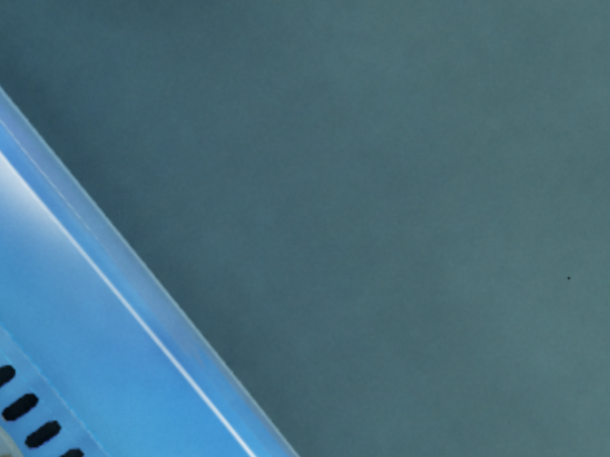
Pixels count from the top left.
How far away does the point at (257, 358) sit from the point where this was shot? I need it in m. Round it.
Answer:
About 0.29 meters from the camera.
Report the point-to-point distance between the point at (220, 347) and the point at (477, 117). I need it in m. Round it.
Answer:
It comes to 0.07 meters.
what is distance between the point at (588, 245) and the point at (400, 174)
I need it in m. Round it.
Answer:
~0.04 meters
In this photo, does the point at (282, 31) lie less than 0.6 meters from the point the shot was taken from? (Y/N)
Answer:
Y
